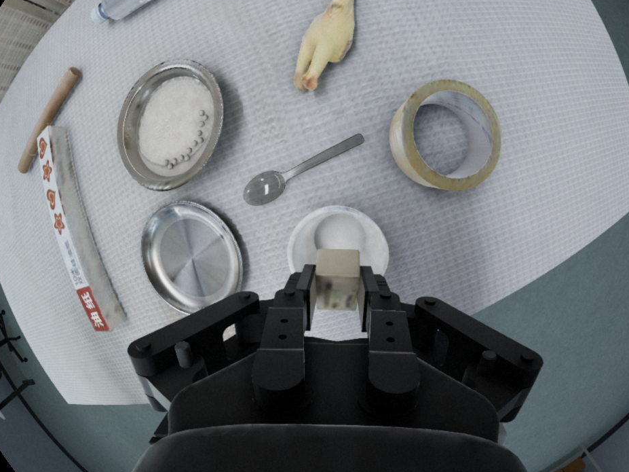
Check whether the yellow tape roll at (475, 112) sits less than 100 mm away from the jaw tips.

no

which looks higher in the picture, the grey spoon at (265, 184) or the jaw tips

the grey spoon at (265, 184)

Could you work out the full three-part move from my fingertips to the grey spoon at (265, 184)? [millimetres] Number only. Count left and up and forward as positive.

+74, +49, +134

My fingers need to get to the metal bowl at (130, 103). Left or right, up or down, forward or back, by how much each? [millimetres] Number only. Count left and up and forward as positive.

+225, +149, +98

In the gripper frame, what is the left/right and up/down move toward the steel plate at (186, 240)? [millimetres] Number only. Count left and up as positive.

+175, -11

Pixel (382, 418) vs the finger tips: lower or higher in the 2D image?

lower

